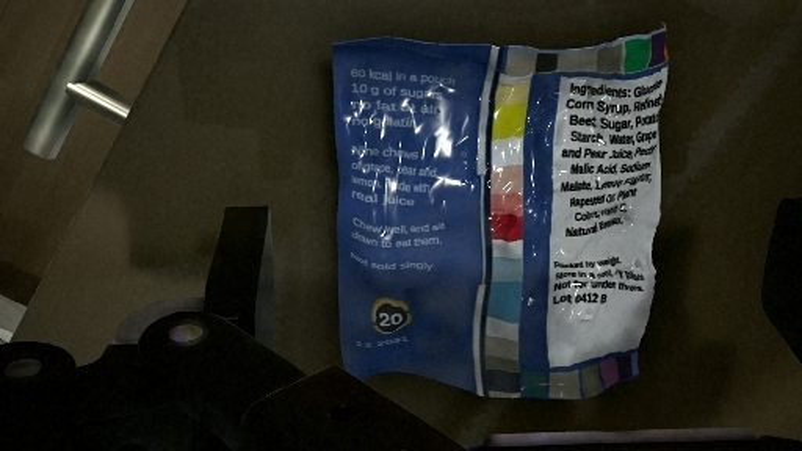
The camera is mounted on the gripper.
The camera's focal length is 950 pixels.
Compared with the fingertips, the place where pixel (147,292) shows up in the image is lower.
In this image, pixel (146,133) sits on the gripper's left.
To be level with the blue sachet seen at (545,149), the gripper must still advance 0.6 cm.
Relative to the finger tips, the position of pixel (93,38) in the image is higher.
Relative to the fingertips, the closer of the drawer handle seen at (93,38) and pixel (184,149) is pixel (184,149).
